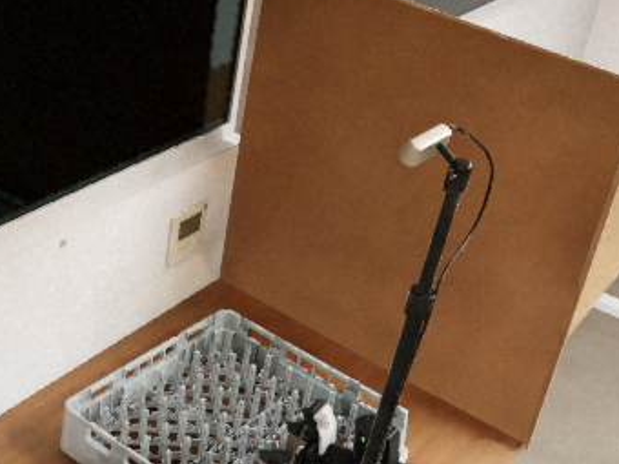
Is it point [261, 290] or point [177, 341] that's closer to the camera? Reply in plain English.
It's point [177, 341].
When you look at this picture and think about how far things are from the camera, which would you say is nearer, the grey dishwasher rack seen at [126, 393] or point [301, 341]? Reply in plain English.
The grey dishwasher rack seen at [126, 393], I think.
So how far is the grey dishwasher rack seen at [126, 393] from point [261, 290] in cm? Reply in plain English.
About 53cm.
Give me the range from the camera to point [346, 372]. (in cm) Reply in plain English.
That's 243cm.
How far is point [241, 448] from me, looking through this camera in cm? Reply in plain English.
Looks like 209cm.
